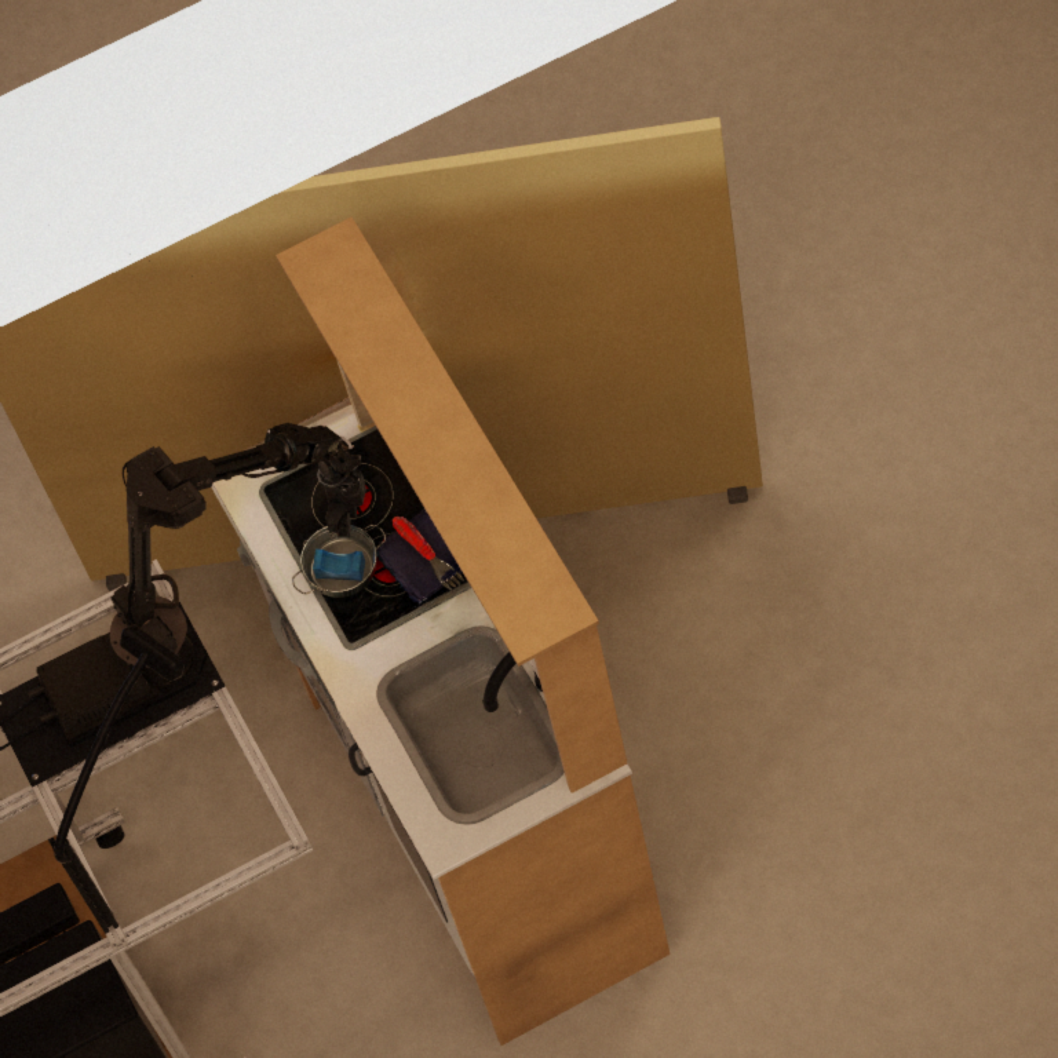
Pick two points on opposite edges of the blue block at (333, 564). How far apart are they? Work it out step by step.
Actual size ~ 6.7 cm
Opposite edges: (313, 564), (365, 566)
Size in the image = sqrt((365 - 313)**2 + (566 - 564)**2) = 52 px
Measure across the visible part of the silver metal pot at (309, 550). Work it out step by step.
Actual size ~ 9.9 cm
Opposite edges: (300, 561), (376, 561)
Size in the image = 376 - 300 = 76 px
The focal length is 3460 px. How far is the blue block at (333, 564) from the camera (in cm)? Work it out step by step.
Distance = focal length * actual size / size in the image = 3460 * 6.7 / 52 = 445.8 cm
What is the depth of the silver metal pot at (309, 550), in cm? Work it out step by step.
Distance = focal length * actual size / size in the image = 3460 * 9.9 / 76 = 450.7 cm
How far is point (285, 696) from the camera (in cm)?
518.7
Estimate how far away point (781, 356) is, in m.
5.359
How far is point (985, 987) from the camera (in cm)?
485.3
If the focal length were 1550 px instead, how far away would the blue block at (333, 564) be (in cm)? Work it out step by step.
Distance = focal length * actual size / size in the image = 1550 * 6.7 / 52 = 199.7 cm
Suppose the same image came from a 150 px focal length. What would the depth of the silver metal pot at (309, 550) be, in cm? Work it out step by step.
Distance = focal length * actual size / size in the image = 150 * 9.9 / 76 = 19.5 cm
